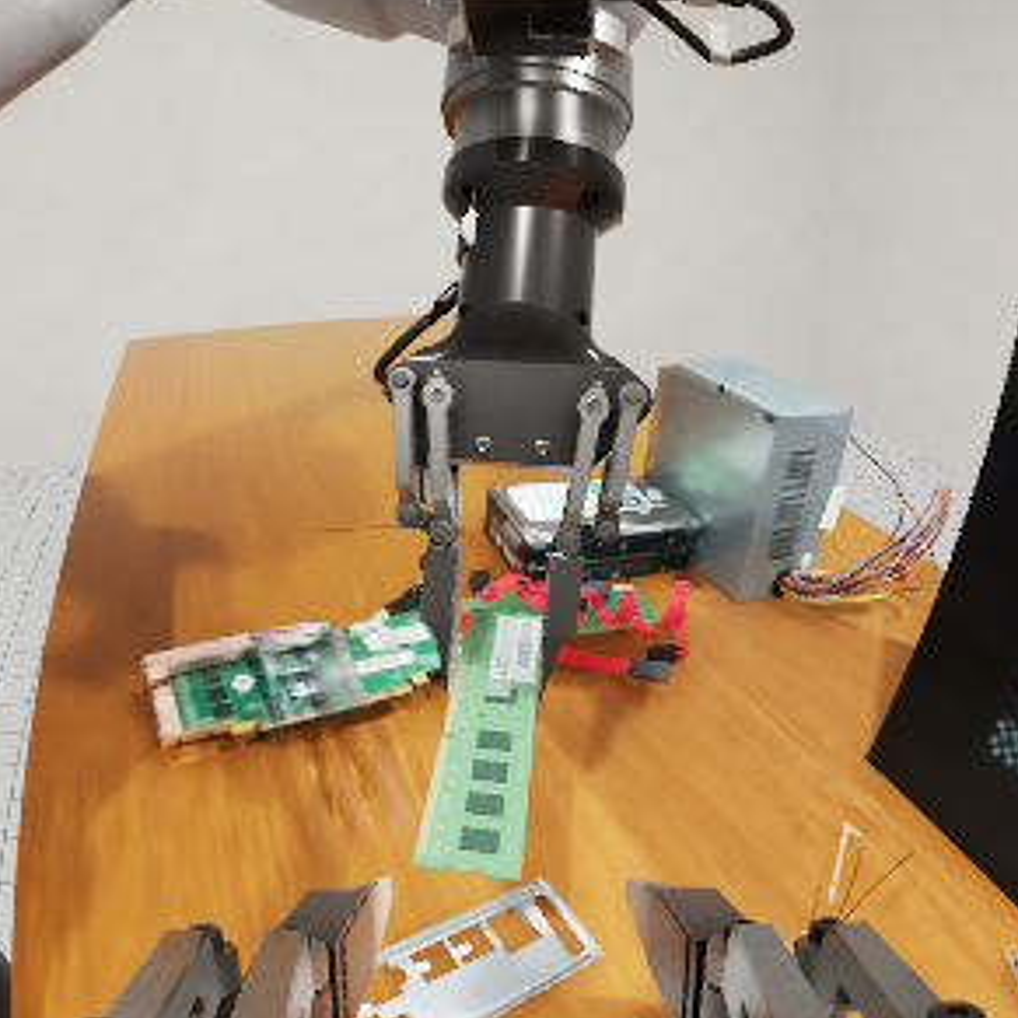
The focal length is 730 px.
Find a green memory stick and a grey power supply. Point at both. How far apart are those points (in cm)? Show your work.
Green memory stick: pixel (470, 778), depth ~ 21.9 cm
Grey power supply: pixel (708, 428), depth ~ 54.0 cm
Gap in the image plane ~ 23.7 cm
Depth gap = 54.0 - 21.9 = 32.1 cm
Total distance = sqrt(gap in the image plane**2 + depth gap**2) = sqrt(23.7**2 + 32.1**2) = 39.9 cm
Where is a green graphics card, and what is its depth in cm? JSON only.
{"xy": [274, 669], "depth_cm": 39.7}
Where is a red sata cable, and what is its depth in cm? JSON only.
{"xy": [669, 617], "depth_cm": 46.6}
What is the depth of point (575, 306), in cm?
23.5
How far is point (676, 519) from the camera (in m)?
0.557
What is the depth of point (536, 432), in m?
0.242
